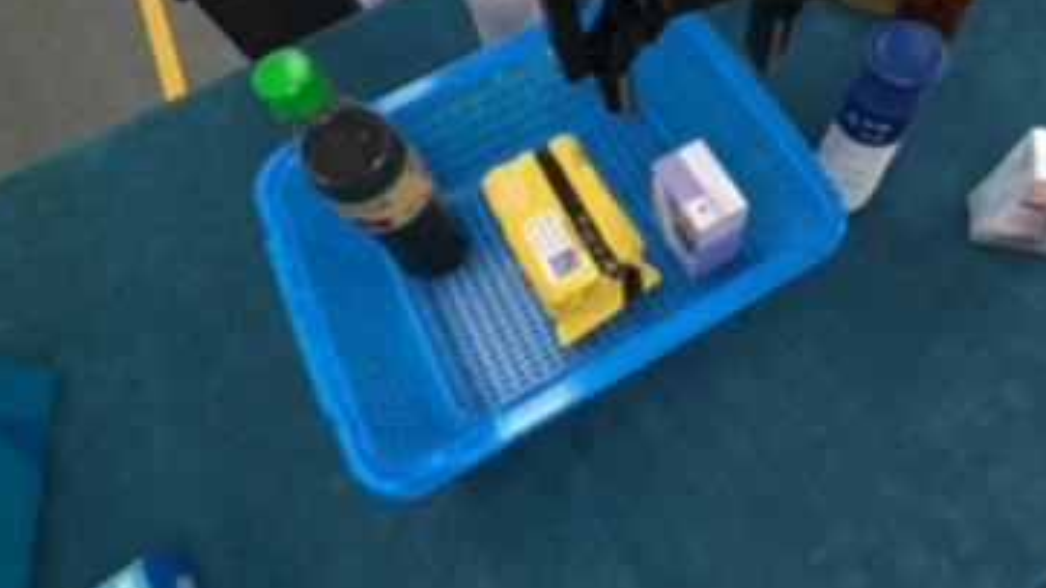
How about the yellow packet, does it exceed 20 centimeters across?

no

Which has more distance from the camera: the dark soda bottle seen at (349, 166) or the yellow packet?

the yellow packet

Give me the longest visible dimension of the yellow packet. Measure in centimetres.

14.6 centimeters

